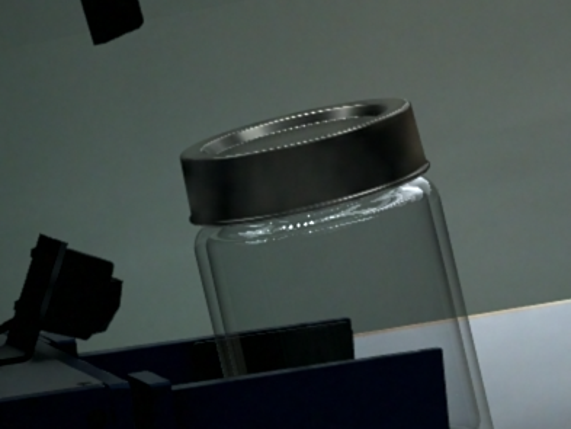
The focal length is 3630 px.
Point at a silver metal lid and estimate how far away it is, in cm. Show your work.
Location: (326, 178)
Edges: (185, 188), (419, 136)
Apparent span = √((419 − 185)² + (188 − 136)²) = 240 px
Actual span ≈ 7.0 cm
Depth = focal length × actual span / apparent span = 3630 × 7.0 / 240 = 105.9 cm
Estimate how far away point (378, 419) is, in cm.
104.4
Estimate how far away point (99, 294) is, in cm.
104.7
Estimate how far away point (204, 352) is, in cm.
111.1
